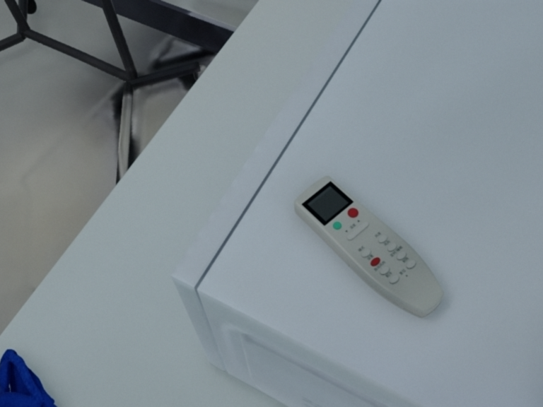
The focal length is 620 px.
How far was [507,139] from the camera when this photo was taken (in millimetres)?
520

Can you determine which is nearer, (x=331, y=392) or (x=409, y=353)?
(x=409, y=353)

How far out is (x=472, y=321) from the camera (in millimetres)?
445

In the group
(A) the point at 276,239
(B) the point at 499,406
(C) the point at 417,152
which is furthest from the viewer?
(C) the point at 417,152

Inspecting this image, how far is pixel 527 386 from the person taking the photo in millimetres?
421

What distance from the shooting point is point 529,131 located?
0.522m

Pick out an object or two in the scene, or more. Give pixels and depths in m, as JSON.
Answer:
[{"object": "white remote control", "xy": [388, 253], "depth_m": 0.455}]

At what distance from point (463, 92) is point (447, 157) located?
7.2 cm

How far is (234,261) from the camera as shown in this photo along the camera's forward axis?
47.8cm

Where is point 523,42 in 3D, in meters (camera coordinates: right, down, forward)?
(0.228, -0.146, 0.571)

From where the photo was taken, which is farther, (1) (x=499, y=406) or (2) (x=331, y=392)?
(2) (x=331, y=392)

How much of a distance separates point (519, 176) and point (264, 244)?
21.0 cm

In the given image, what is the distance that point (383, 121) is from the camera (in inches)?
21.10

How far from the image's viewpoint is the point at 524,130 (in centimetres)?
52.3

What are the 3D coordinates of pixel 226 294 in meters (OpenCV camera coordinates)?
(-0.034, 0.068, 0.465)

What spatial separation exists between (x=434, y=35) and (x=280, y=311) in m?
0.303

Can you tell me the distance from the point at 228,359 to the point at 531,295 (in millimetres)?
293

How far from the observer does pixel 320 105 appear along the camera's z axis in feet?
1.798
